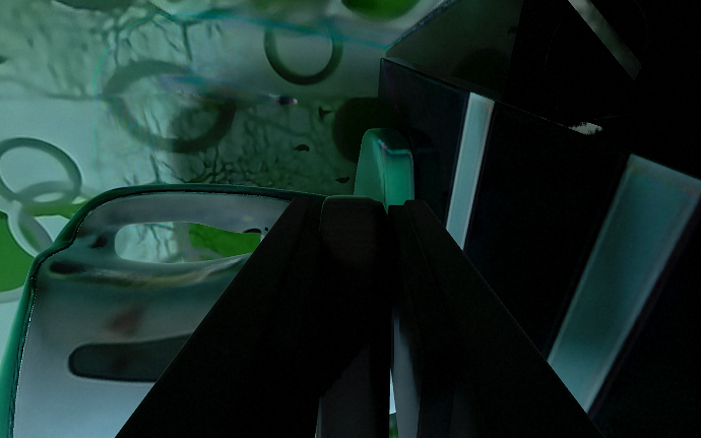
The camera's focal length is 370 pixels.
What's the depth to pixel [188, 325]?
Answer:
Around 215 mm
Give an estimate of the distance between pixel [23, 132] and pixel [391, 186].
Answer:
Around 286 mm
how far away is pixel [391, 186] from the camera in this shot
Answer:
Around 263 mm
Taking depth into account, what's the distance between pixel [188, 325] and pixel [101, 429]?
Answer:
Around 63 mm
Which of pixel [101, 429] and pixel [246, 120] is at the front, depth-wise?
Answer:
Pixel [101, 429]
Say how far pixel [246, 120] is from pixel [326, 350].
Answer:
Around 301 mm
